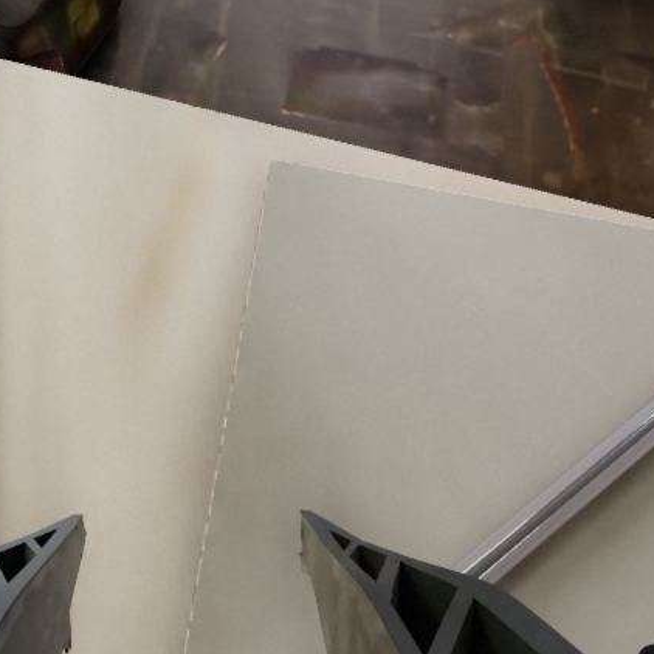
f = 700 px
> Am I closer to point (546, 395) or to point (129, 515)? Format: JSON
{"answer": "point (129, 515)"}
> Give me the depth of point (430, 399). Use cm. Format: JSON
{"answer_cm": 16}
> For a straight-on approach to point (430, 399), what lateral and vertical repositioning does the gripper need first? Use cm. Format: JSON Count right and down as positive.
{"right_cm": 5, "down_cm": -2}
